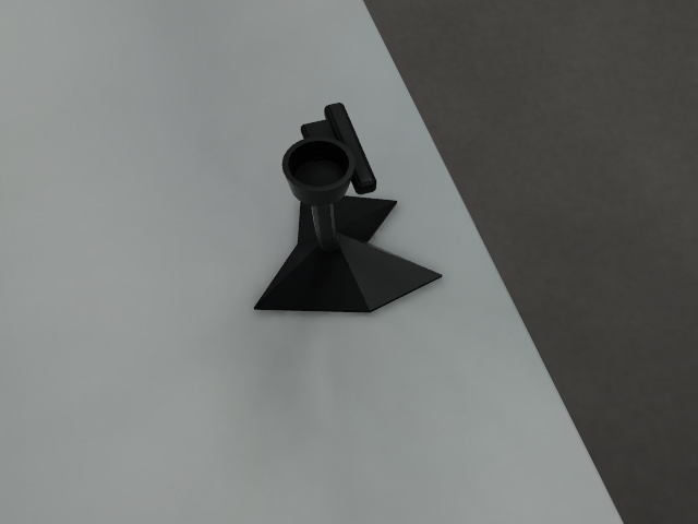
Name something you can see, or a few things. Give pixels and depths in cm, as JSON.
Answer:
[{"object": "black scanner stand", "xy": [352, 275], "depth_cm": 69.9}]

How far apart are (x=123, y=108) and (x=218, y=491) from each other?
0.429 metres

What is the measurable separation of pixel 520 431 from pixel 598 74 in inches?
59.49

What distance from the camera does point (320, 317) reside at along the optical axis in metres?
0.691

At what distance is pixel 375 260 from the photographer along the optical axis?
70.8 cm

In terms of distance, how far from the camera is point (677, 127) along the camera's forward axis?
1.842 metres

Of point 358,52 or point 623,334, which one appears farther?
point 623,334

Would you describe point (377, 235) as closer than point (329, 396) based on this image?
No

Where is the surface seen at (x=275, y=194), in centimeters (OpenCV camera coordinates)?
(-7.1, -6.5, 76.9)

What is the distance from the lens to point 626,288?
1.587 meters

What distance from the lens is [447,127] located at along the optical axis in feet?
6.027

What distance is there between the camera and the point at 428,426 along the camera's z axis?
63.4 cm

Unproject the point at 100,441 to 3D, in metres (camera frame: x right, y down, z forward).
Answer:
(-0.195, 0.141, 0.625)

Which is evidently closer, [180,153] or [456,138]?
[180,153]

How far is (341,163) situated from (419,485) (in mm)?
254

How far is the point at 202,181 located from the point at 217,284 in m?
0.122

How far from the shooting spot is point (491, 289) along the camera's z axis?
70.8cm

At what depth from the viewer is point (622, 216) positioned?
1691 mm
